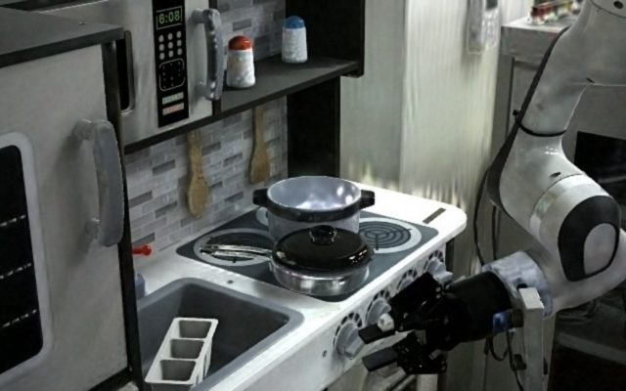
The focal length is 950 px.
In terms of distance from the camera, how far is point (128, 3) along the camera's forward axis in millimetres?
923

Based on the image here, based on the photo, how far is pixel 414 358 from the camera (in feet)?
3.65

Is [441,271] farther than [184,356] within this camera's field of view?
Yes

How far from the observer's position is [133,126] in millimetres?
965

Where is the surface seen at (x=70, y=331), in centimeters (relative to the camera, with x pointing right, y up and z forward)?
(-18.8, -10.6, 74.0)

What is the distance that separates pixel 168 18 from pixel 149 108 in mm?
95

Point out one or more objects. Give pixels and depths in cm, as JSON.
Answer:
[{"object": "black pot lid", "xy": [320, 242], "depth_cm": 111.9}, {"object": "tray", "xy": [186, 342], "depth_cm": 103.9}, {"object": "metal pan", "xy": [297, 284], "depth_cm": 109.8}, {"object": "wooden utensil", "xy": [198, 206], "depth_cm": 125.8}, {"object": "hob knob", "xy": [348, 350], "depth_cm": 110.0}, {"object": "white shaker", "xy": [296, 40], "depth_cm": 127.8}]

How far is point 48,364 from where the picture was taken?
0.73 metres

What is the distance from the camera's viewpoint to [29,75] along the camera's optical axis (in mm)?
656

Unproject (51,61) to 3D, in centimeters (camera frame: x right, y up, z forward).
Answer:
(-18.4, 9.4, 66.9)

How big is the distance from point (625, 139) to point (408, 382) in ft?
1.69

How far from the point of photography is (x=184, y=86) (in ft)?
3.33

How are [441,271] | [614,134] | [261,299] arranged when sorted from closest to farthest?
[261,299] → [441,271] → [614,134]

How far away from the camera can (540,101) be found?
110.7 cm

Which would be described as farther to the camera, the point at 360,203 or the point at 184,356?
the point at 360,203

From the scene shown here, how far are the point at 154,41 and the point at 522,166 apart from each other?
46.4 cm

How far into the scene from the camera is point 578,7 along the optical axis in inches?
63.91

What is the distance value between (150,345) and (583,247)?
0.50 meters
